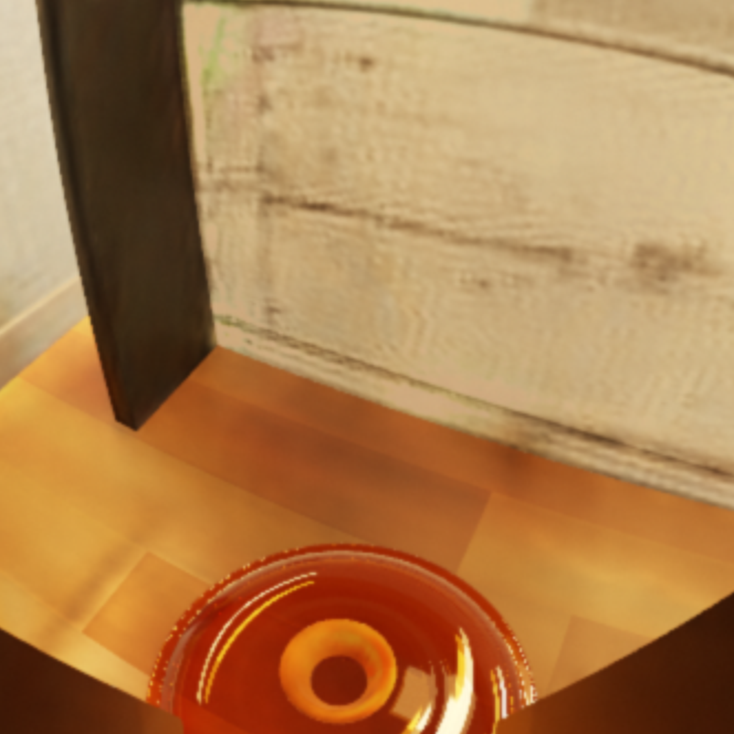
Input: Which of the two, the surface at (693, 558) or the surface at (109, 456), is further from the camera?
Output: The surface at (109, 456) is further away.
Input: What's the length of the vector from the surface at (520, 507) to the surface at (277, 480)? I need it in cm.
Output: About 6.9 cm.
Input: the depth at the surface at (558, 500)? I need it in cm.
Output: It's about 18.2 cm away.
